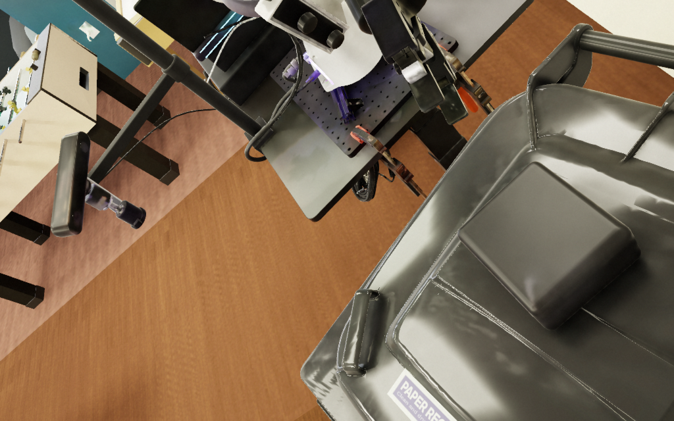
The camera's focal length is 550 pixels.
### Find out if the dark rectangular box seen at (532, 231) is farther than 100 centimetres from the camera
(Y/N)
N.

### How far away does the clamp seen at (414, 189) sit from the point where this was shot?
Roughly 114.5 centimetres from the viewpoint.

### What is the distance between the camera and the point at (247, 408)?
I'd estimate 205.6 centimetres.

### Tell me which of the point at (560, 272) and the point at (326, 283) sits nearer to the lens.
The nearer one is the point at (560, 272).

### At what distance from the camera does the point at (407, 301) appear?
Close to 58.8 centimetres.

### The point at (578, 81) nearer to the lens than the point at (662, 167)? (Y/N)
N.

